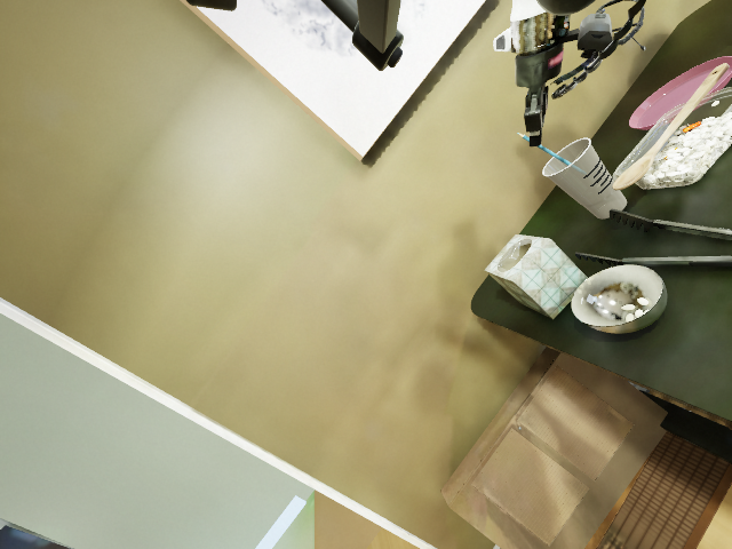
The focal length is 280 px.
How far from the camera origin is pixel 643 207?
58.0cm

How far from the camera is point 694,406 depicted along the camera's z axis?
1.124 feet

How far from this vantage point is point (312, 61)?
0.689 m

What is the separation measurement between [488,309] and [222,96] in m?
0.879

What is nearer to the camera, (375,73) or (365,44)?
(365,44)

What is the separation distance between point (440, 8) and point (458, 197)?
0.481 m

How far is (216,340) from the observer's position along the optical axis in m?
0.752

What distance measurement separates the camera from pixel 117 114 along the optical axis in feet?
2.171

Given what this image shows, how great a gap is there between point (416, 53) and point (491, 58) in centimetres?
24.8

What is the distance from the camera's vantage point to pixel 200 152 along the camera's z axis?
0.701m

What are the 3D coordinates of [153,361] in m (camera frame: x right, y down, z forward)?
(-0.549, 0.227, 0.728)

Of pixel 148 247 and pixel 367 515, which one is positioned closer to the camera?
pixel 148 247

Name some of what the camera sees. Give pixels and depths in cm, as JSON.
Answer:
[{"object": "clear plastic container", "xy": [722, 127], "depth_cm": 49.7}, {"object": "brown wooden spoon", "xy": [641, 167], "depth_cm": 55.1}, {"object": "round bowl", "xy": [621, 283], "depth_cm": 48.4}, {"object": "tall plastic cup", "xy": [575, 183], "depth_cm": 59.6}]

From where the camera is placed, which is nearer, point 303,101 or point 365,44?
point 365,44

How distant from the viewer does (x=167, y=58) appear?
2.195 ft

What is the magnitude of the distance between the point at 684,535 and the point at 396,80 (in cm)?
140.4

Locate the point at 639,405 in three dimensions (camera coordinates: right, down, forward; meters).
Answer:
(0.861, 0.411, 0.884)

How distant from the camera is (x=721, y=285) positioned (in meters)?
0.396
